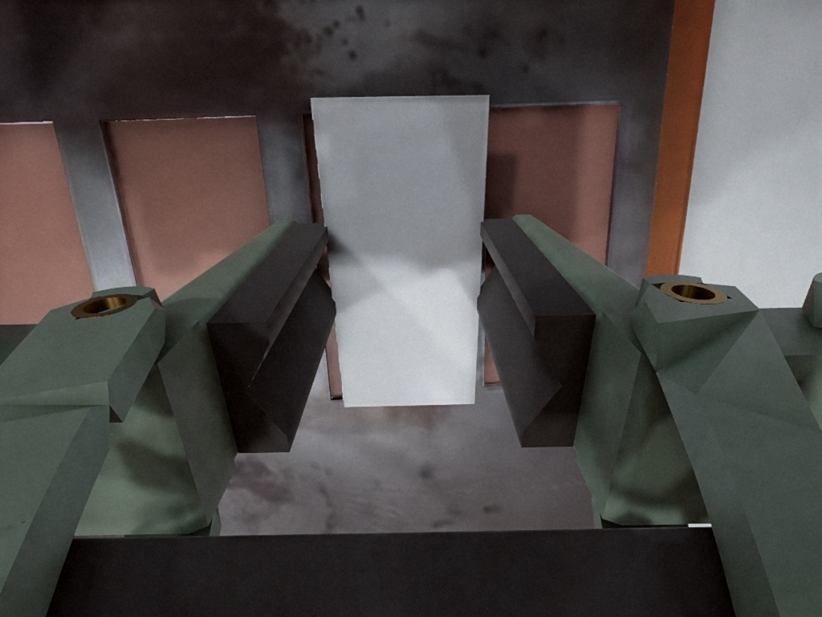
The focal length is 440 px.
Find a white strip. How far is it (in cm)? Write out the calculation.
Location: (427, 270)
Edges: (400, 96), (405, 405)
Size in the image = sqrt((405 - 400)**2 + (405 - 96)**2) = 309 px
Actual size ~ 7.4 cm
Depth = focal length * actual size / size in the image = 440 * 7.4 / 309 = 10.5 cm
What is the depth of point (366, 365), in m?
0.112
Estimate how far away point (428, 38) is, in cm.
10.4
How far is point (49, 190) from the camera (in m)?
0.107
